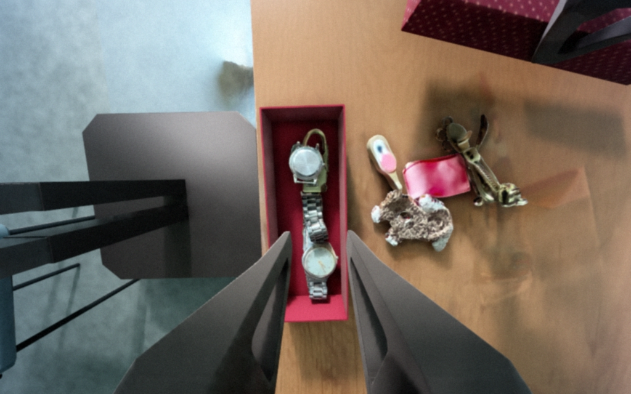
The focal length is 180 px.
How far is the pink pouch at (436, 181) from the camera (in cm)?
16.2
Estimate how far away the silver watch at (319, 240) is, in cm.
16.7
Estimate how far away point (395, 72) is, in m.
0.167
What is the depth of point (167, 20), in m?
0.822
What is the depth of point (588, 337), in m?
0.197
